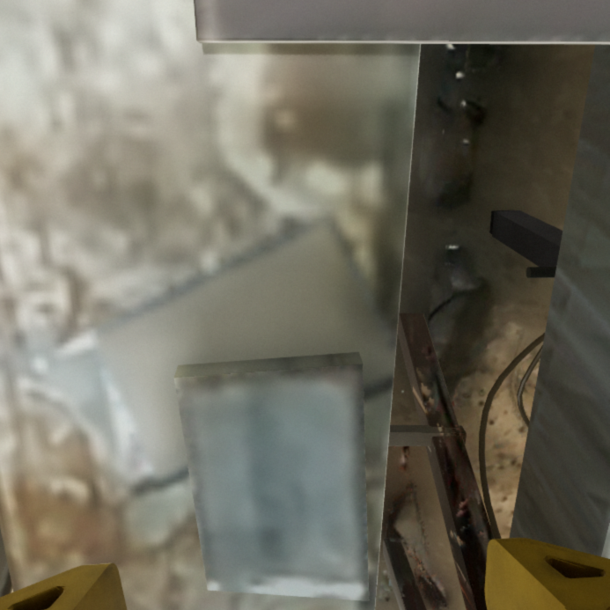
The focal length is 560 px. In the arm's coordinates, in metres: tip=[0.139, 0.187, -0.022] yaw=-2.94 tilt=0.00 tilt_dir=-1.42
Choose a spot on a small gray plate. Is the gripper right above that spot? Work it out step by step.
Small gray plate: at (271, 525)
Where the gripper would land: (298, 511)
Gap right in the picture ≈ -0.005 m
Gap up in the picture ≈ -0.003 m
Picture right, in the arm's axes = (cos(yaw), sin(yaw)) = (cos(-2.94), sin(-2.94)) = (-0.980, -0.200)
Picture up, in the arm's axes = (-sin(yaw), cos(yaw)) = (0.200, -0.980)
Move = gap right × picture right + gap up × picture up = -0.005 × (-0.980, -0.200) + (-0.003) × (0.200, -0.980) = (0.004, 0.004) m
Goal = tip + move = (0.139, 0.187) + (0.004, 0.004) = (0.143, 0.191) m
Length of the move = √(0.004² + 0.004²) = 0.006 m
Lined up (within 0.02 m)? 0.006 < 0.02, so yes
